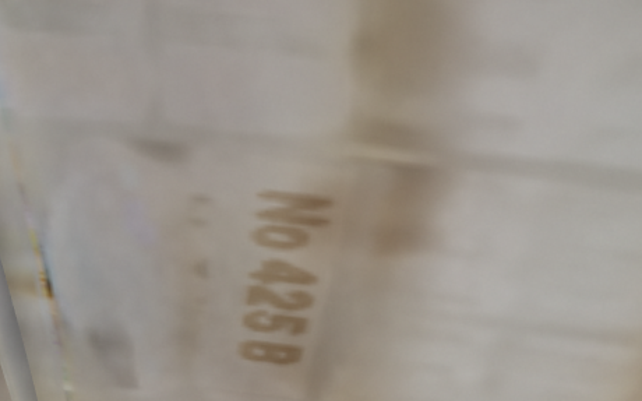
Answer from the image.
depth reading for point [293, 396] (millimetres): 226
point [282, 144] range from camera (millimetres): 163
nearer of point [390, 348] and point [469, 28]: point [469, 28]
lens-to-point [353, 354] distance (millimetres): 211
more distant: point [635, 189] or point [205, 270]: point [205, 270]
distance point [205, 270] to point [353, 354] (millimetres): 50
